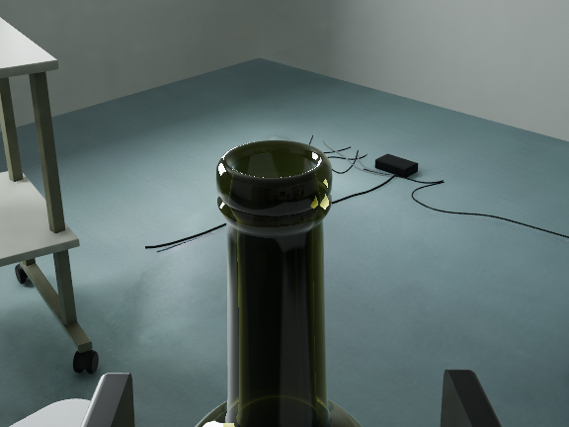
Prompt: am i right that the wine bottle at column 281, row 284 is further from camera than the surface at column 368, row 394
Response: Nope

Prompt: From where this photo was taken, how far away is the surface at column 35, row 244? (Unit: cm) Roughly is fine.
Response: Around 198cm

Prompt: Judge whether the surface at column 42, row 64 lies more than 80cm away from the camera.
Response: Yep

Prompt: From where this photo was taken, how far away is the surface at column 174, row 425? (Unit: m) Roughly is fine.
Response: Around 1.95m

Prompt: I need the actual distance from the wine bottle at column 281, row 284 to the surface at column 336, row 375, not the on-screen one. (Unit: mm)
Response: Around 1956mm

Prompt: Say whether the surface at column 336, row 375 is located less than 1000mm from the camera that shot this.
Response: Nope

